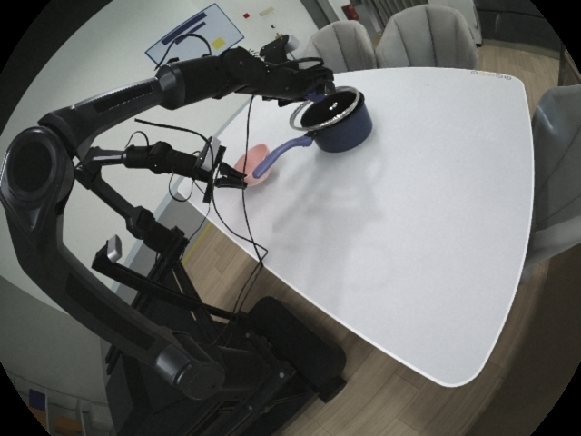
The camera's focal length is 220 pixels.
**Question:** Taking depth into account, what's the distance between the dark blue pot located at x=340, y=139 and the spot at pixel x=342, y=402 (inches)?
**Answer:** 42.5

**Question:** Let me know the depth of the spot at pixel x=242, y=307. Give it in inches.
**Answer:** 54.3

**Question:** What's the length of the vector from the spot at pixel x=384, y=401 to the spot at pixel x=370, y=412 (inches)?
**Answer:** 3.3

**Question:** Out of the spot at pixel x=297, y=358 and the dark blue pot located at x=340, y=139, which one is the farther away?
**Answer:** spot at pixel x=297, y=358

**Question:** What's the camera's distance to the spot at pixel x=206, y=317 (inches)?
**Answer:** 20.5

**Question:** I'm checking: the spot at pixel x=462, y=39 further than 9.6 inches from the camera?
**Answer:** yes

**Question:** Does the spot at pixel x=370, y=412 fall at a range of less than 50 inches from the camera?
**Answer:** yes

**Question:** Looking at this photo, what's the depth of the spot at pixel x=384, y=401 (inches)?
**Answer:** 26.8

